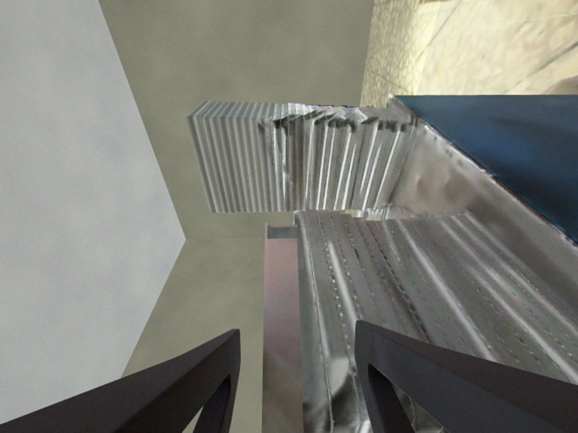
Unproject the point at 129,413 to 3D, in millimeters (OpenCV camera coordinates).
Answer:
(-20, 25, 32)

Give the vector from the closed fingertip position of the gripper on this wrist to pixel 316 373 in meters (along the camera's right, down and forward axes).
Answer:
(0.010, 0.030, 0.030)

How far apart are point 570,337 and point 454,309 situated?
72 mm

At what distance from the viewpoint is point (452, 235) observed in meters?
0.241

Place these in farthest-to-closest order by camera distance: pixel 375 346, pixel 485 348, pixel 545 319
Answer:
pixel 545 319 → pixel 485 348 → pixel 375 346

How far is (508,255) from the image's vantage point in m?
0.222

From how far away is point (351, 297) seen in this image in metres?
0.162

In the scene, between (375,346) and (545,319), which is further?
(545,319)

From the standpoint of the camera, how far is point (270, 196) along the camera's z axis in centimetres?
47.9

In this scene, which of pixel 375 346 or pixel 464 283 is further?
pixel 464 283

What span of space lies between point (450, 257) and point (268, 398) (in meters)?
0.199

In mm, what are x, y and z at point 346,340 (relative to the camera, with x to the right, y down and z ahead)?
(31, 67, 136)

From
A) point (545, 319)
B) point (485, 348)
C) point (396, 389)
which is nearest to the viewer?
point (396, 389)

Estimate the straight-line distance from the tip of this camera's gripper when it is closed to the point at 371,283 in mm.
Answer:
104

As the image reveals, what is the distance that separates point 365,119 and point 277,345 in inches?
16.17

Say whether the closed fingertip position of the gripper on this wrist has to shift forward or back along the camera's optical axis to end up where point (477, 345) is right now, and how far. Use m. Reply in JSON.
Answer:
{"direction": "forward", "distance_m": 0.057}

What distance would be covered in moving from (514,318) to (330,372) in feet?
0.460

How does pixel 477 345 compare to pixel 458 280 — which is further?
pixel 458 280

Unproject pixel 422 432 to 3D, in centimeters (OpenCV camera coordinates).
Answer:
(5.9, 9.6, 11.1)

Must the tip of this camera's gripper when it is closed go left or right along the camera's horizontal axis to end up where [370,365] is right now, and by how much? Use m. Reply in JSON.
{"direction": "right", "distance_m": 0.021}

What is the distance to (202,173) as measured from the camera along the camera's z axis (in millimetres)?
448

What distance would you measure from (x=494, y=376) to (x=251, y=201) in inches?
18.22

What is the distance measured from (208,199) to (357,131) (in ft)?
0.961

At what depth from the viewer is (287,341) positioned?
8.7 centimetres

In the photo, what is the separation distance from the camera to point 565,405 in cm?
2.8

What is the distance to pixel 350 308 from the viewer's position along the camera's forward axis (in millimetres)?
154

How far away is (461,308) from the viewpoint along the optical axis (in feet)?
0.560
